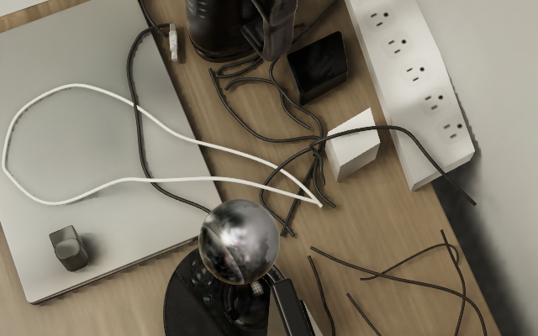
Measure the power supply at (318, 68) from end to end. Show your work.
True size ≈ 6.6 cm
Endpoints: (291, 81), (346, 56)
Size in pixels = √((346 - 291)² + (81 - 56)²) = 60 px
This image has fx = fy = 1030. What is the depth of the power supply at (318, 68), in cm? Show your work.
Distance = focal length · true size / size in pixels = 1030 · 6.6 / 60 = 113.3 cm
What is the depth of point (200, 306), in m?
1.011
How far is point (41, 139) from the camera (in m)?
1.108
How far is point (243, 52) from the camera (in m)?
1.149
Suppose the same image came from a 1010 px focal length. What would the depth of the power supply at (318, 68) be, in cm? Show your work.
Distance = focal length · true size / size in pixels = 1010 · 6.6 / 60 = 111.1 cm
